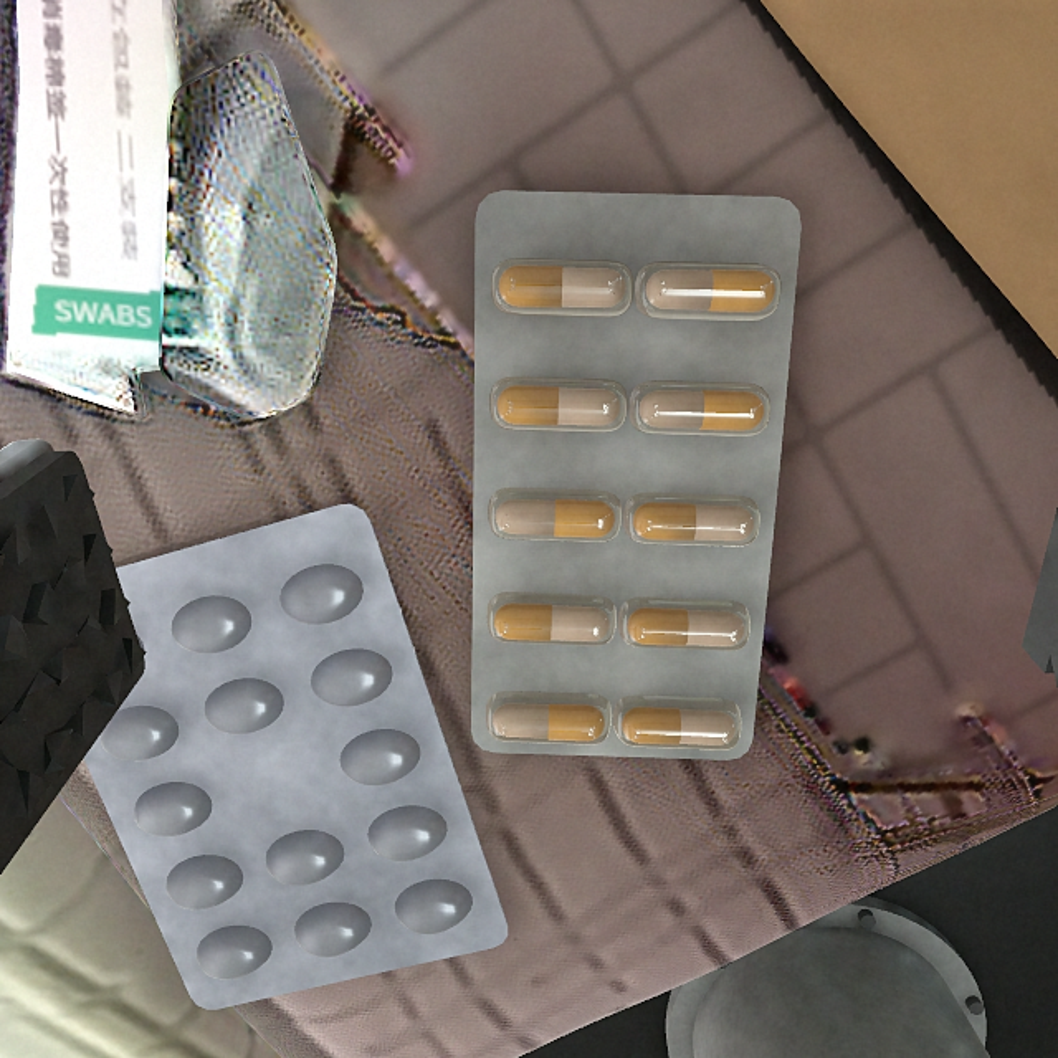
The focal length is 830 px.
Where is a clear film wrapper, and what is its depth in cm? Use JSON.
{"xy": [230, 215], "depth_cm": 14.0}
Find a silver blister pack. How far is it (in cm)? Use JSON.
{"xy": [240, 708], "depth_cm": 16.0}
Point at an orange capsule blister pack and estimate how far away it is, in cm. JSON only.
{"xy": [633, 486], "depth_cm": 15.1}
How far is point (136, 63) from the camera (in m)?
0.136
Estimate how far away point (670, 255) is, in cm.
14.2
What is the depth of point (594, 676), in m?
0.160
